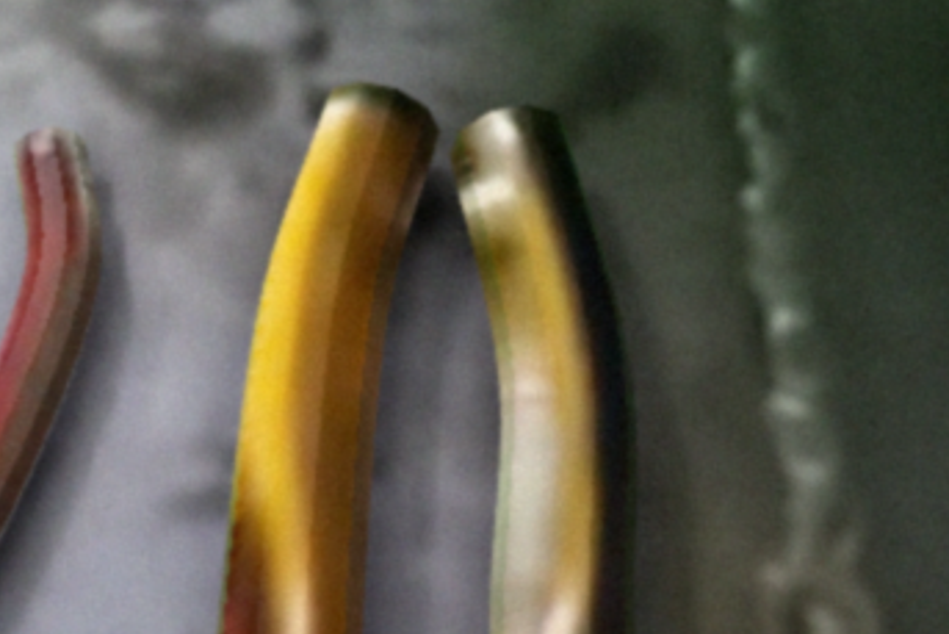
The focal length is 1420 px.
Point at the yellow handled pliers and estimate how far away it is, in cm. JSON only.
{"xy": [336, 328], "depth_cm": 17.7}
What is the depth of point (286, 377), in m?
0.174
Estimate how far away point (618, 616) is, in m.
0.161
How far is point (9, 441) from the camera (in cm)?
17.9
